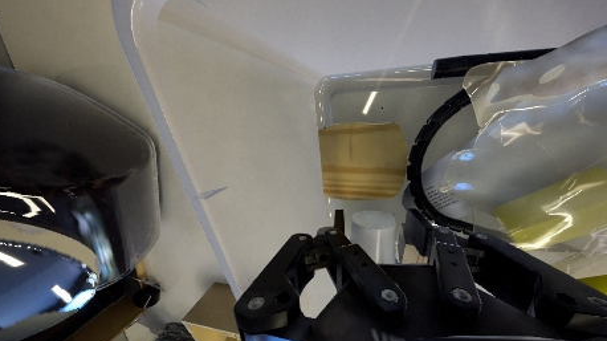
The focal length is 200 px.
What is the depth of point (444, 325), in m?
0.07
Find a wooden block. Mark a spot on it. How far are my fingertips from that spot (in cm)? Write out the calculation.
Where the fingertips would meet: at (374, 219), depth ≈ 17.1 cm
Wooden block: at (362, 158), depth ≈ 15.5 cm
Ahead = object depth - fingertip depth = 15.5 - 17.1 = -1.6 cm
Right of the fingertips ≈ -1.2 cm
Down from the fingertips ≈ -4.9 cm
Total distance = √(ahead² + right² + down²) = √((-1.6)² + (-1.2)² + (-4.9)²) = 5.3 cm
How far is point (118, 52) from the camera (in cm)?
17.4
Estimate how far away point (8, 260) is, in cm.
11.3
